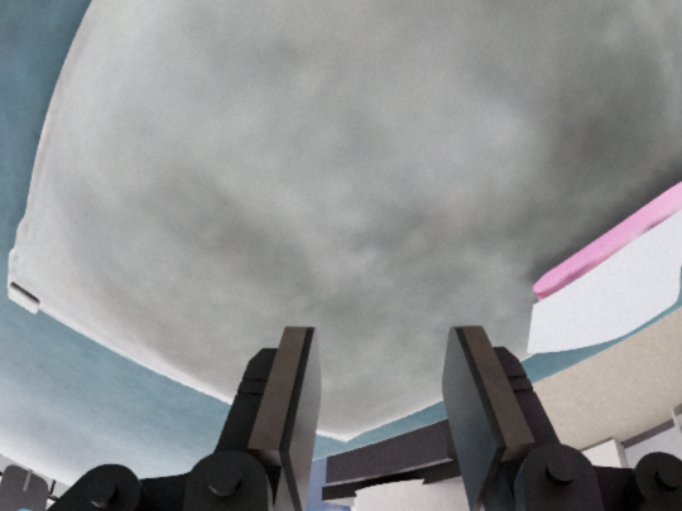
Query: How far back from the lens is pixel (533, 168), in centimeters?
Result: 7.5 centimeters
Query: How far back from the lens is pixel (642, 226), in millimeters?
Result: 76 millimeters
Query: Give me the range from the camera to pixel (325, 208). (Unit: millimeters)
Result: 85 millimeters
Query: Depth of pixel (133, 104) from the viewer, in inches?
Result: 2.7 inches
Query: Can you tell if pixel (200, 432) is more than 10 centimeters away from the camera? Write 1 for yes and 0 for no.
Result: 1
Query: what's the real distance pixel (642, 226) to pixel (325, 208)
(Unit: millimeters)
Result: 77 millimeters
